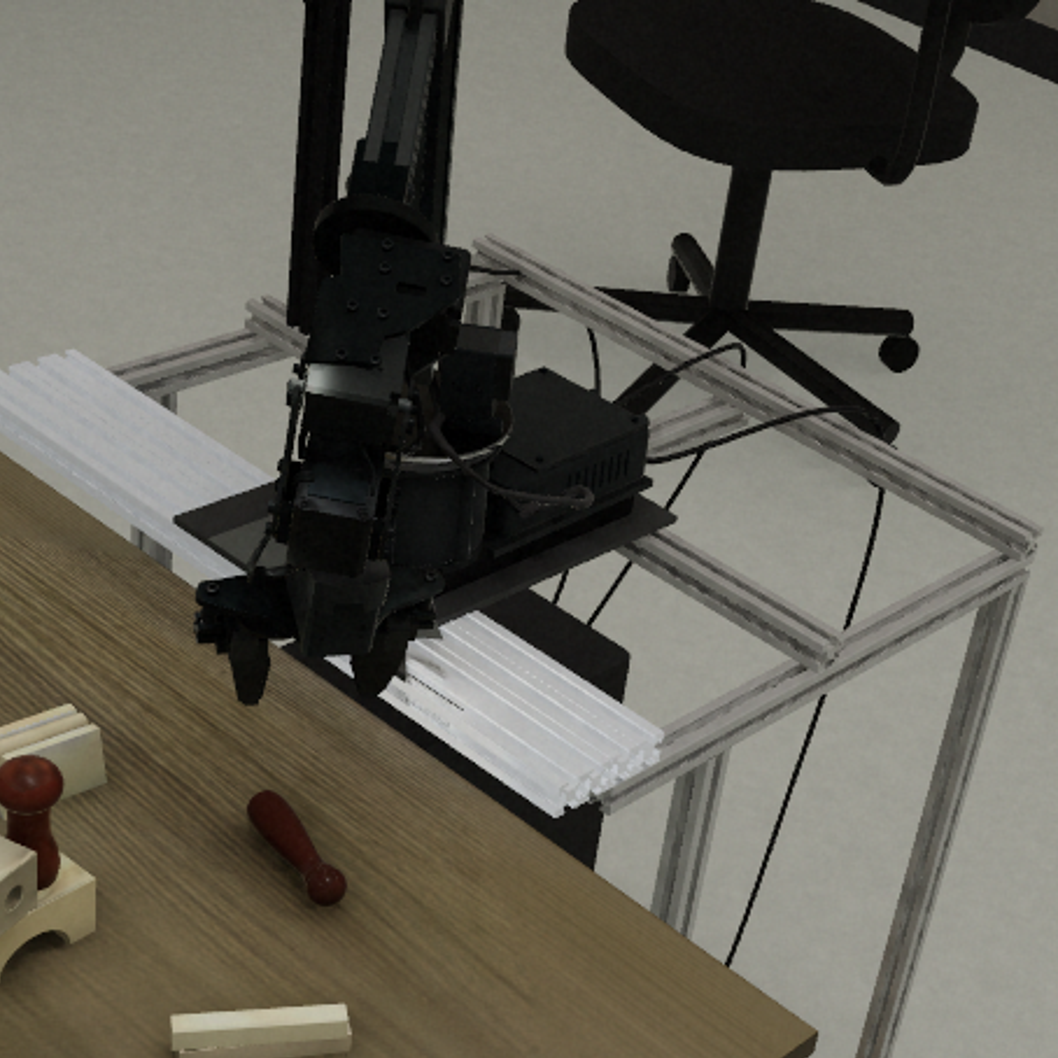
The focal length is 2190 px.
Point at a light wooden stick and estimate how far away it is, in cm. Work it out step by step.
Position in the image: (189, 1031)
Edges: (170, 1033), (347, 1020)
Size in pixels = √((347 - 170)² + (1033 - 1020)²) = 177 px
Physical size ≈ 6.9 cm
Distance from the camera = focal length · physical size / size in pixels = 2190 · 6.9 / 177 = 85.4 cm
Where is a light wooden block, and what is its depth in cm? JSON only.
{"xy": [75, 912], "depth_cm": 91.5}
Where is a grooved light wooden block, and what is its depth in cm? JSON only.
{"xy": [82, 749], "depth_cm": 99.1}
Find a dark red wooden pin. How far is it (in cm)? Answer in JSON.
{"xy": [22, 777], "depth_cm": 87.2}
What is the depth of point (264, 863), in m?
0.986
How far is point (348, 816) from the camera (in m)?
1.024
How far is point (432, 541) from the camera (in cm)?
117.5
